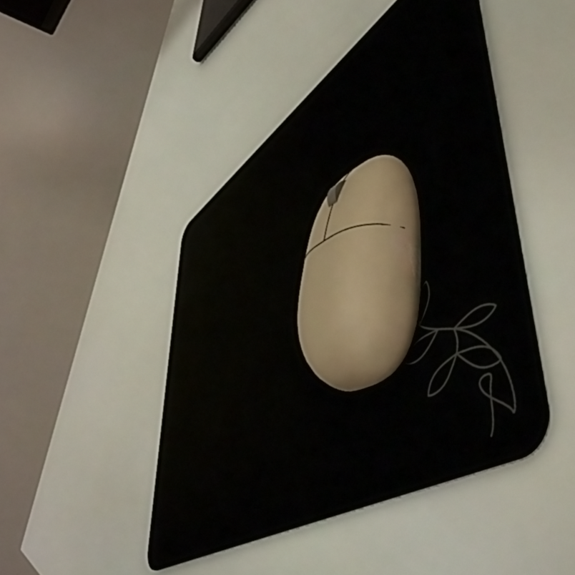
From the look of it, the beige mouse near (353, 227) is thirty centimetres from the camera.
The distance between the lens and point (214, 281) is forty-eight centimetres.
Looking through the camera, point (352, 280) is about twenty-nine centimetres away.
For point (134, 493) versus point (59, 450), closer to the camera is point (134, 493).
Point (485, 336) sits twenty-six centimetres from the camera.
Checking point (568, 408) against point (62, 499), the one with less depth is point (568, 408).
